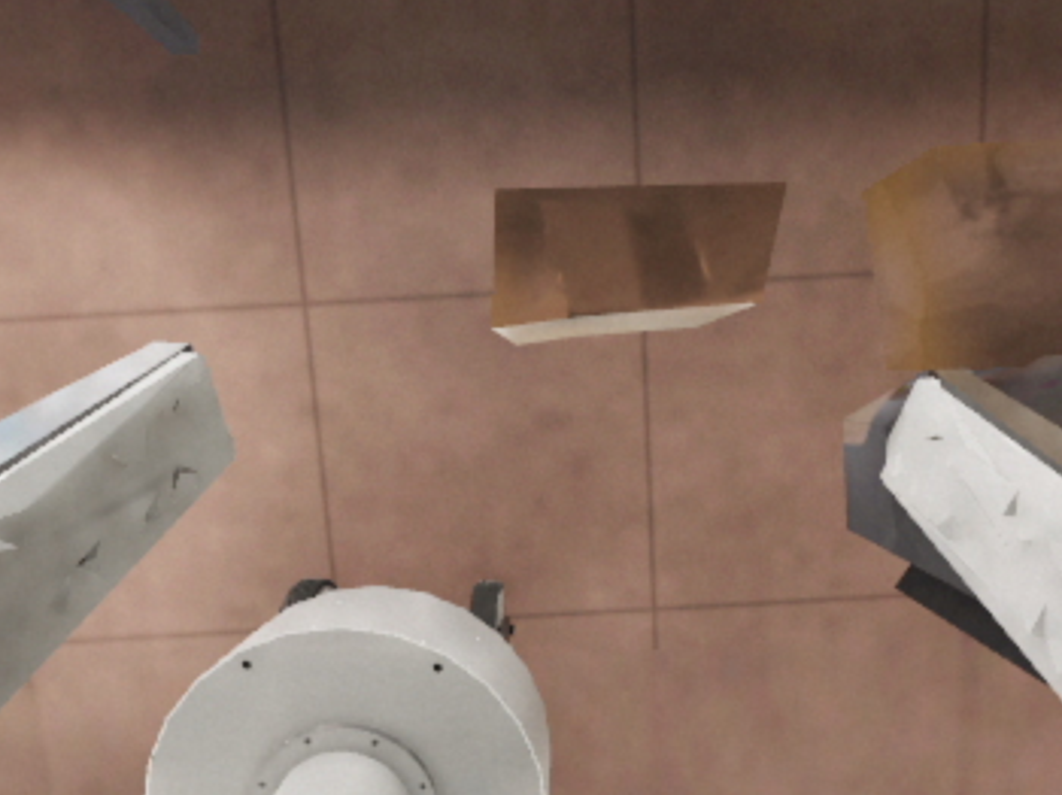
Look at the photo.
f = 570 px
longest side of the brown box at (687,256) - 326 millimeters
